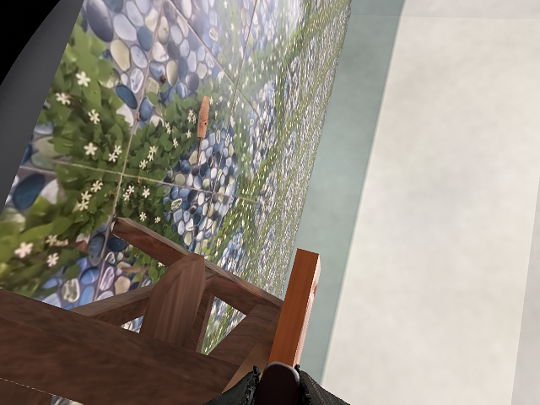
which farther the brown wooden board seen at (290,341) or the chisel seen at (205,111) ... chisel
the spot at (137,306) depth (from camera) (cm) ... 25
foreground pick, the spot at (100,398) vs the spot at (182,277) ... spot at (100,398)
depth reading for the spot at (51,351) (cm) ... 17
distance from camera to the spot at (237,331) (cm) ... 27
